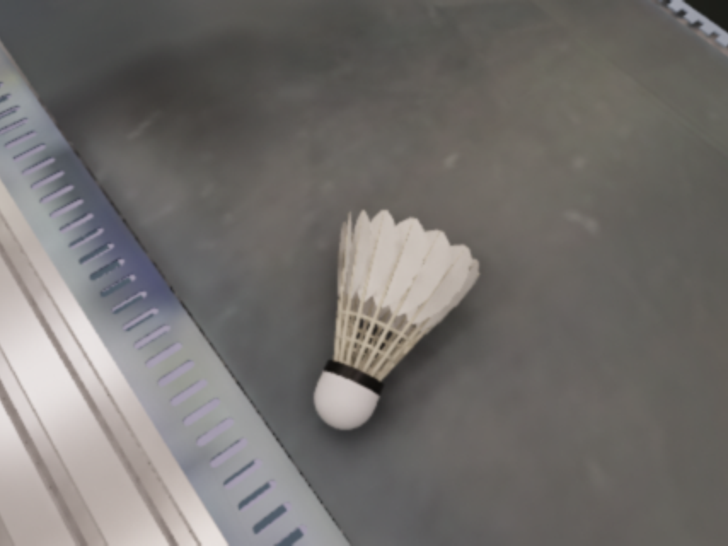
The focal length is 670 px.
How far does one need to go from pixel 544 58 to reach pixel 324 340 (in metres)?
0.223

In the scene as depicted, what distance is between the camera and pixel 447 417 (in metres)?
0.295

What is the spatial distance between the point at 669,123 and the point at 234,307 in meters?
0.263

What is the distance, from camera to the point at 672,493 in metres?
0.284

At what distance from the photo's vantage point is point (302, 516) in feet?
0.896

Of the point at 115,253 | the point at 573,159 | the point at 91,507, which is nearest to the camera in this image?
the point at 91,507

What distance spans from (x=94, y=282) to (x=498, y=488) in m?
0.208

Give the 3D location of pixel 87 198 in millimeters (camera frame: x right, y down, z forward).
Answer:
(-143, -38, 342)

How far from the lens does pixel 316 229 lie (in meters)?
0.339

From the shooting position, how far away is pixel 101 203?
341 mm

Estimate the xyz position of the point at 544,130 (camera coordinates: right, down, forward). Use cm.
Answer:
(10.1, -7.9, 37.6)

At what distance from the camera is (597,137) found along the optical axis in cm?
37.5

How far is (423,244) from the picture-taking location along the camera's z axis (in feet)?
0.887

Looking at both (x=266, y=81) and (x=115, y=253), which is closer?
(x=115, y=253)

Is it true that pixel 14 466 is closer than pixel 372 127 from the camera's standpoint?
Yes

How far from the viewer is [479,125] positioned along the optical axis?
0.376 metres

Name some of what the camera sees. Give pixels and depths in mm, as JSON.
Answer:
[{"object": "shuttlecock", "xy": [418, 278], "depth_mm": 274}]

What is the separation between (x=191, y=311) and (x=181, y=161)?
0.090 metres
